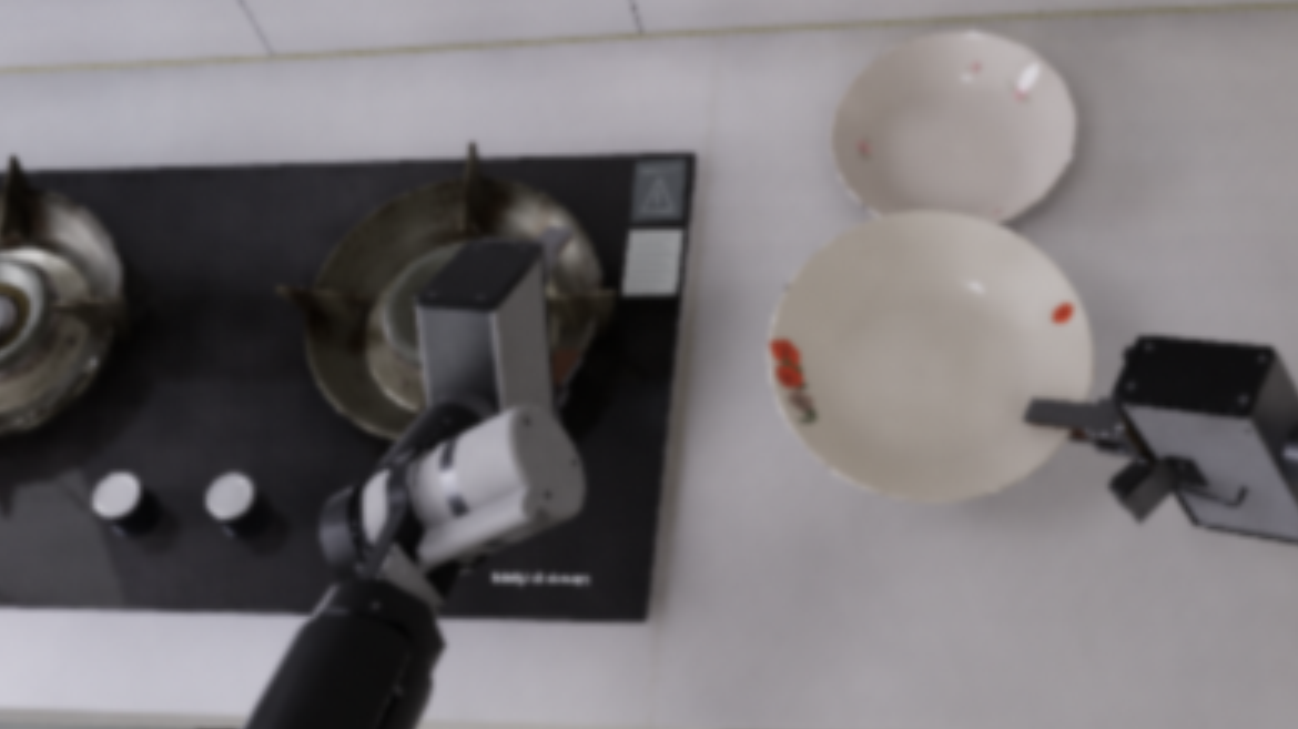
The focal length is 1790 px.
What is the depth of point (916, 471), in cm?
111.7
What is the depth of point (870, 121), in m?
1.409
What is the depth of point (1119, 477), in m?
1.048
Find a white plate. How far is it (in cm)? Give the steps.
Position in the image: (966, 311)
Opposite edges: (769, 356), (1094, 356)
Size in pixels = 1094 - 769 = 325 px
Actual size ≈ 20.3 cm
Depth = focal length · actual size / size in pixels = 1790 · 20.3 / 325 = 111.8 cm
